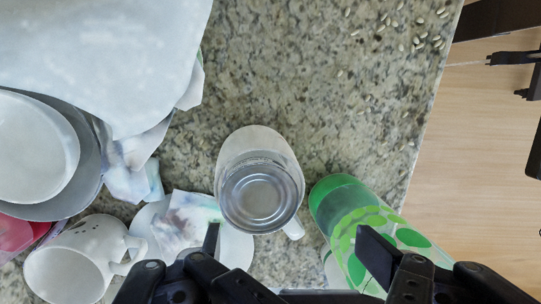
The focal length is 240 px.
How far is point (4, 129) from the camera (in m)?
0.285
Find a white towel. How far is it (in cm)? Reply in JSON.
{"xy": [123, 29], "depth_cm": 14.2}
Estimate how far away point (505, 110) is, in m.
1.186
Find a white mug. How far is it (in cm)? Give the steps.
Position in the image: (74, 280)
Endpoints: (60, 233), (107, 286)
Apparent span = sqrt((107 - 60)**2 + (286 - 233)**2) = 71 px
Actual span ~ 8.7 cm
Distance from the camera = focal length * actual span / apparent span = 240 * 8.7 / 71 = 29.4 cm
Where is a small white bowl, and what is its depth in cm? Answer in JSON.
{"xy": [8, 129], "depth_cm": 28.7}
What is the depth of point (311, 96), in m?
0.303
